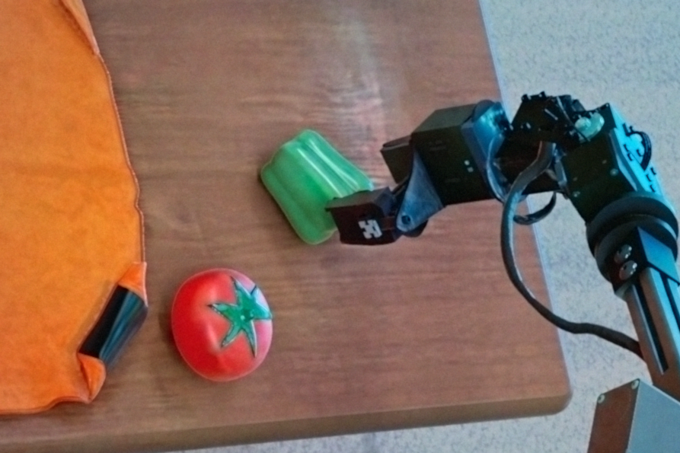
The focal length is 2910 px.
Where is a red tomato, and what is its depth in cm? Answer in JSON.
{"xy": [219, 298], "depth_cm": 152.6}
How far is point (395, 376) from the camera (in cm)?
164.5
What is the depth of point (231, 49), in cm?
164.9
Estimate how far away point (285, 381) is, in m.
1.595
